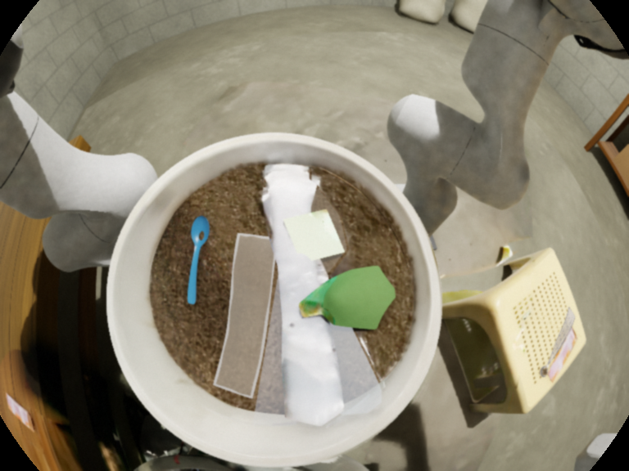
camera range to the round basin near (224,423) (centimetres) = 17.7
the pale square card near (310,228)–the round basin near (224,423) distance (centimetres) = 21.0
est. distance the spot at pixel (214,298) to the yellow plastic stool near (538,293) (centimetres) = 59.6
